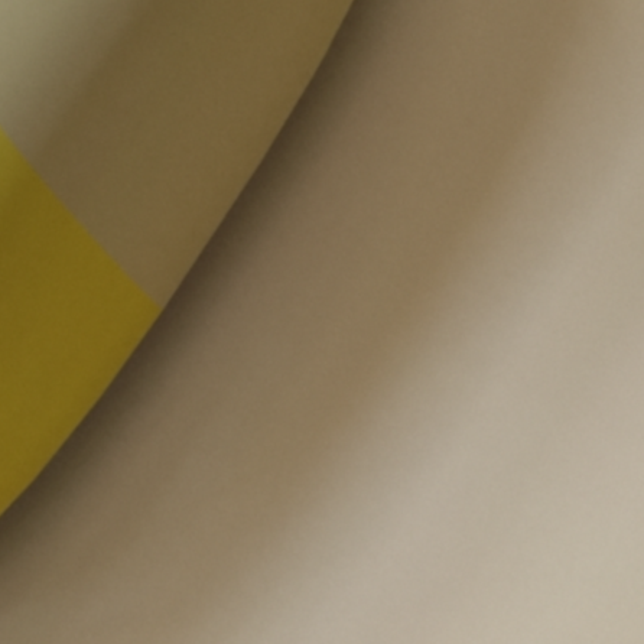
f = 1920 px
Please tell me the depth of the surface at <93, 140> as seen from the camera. 230 mm.
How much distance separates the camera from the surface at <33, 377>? 230 mm.
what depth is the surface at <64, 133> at 229 mm.
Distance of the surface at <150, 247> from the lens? 239 mm.
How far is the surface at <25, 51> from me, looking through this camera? 232 mm.
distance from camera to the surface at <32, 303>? 227 mm.
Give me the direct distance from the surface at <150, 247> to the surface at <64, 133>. 19 mm.
